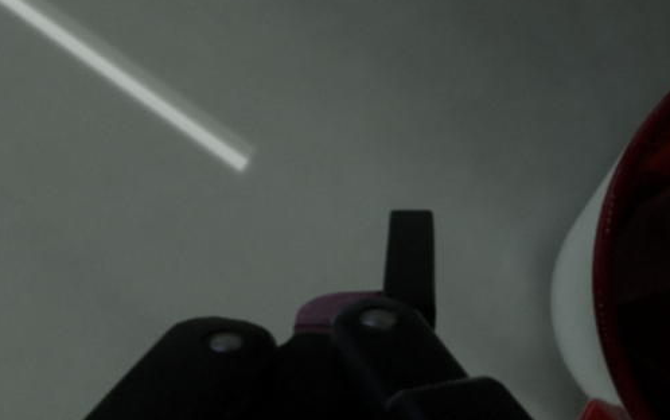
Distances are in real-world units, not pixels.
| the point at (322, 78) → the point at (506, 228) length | 7cm |
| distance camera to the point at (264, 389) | 12cm |
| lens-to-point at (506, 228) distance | 27cm |
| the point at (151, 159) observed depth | 28cm |
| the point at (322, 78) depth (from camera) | 28cm |
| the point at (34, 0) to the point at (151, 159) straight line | 6cm |
